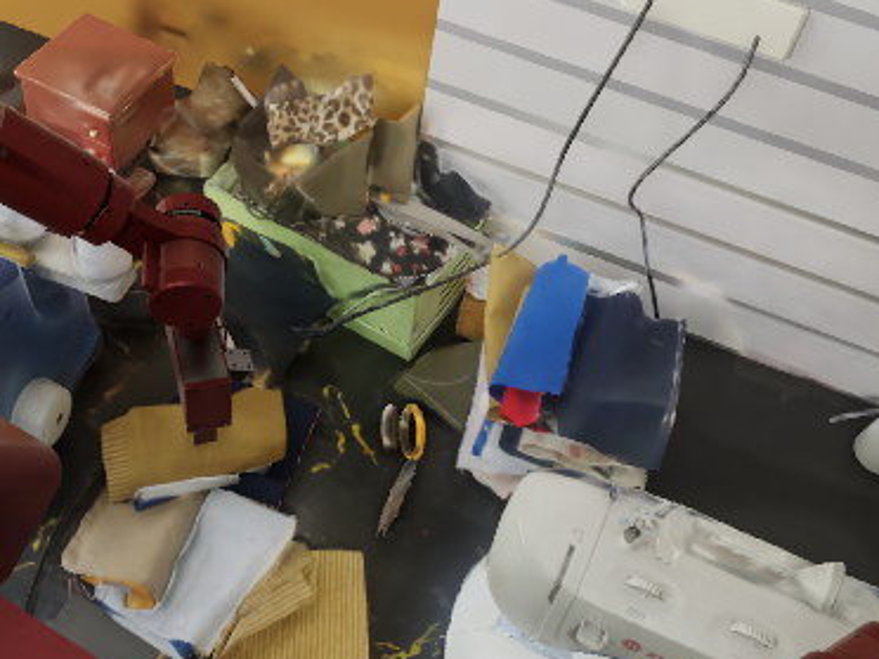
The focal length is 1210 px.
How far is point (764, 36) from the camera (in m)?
1.138
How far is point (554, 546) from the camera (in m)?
0.959
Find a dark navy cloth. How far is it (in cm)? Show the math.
Location: (632, 348)
Opposite edges: (569, 358), (677, 394)
Size in pixels = √((677 − 569)² + (394 − 358)²) = 114 px
Actual size ≈ 11.6 cm
Distance = focal length × actual size ÷ size in pixels = 1210 × 11.6 ÷ 114 = 123.1 cm
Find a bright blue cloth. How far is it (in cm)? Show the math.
Location: (523, 357)
Opposite edges: (515, 321), (571, 344)
Size in pixels = √((571 − 515)² + (344 − 321)²) = 61 px
Actual size ≈ 6.7 cm
Distance = focal length × actual size ÷ size in pixels = 1210 × 6.7 ÷ 61 = 132.9 cm
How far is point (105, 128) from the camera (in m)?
1.365
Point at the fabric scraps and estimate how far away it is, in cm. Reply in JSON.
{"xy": [289, 133], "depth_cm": 141.9}
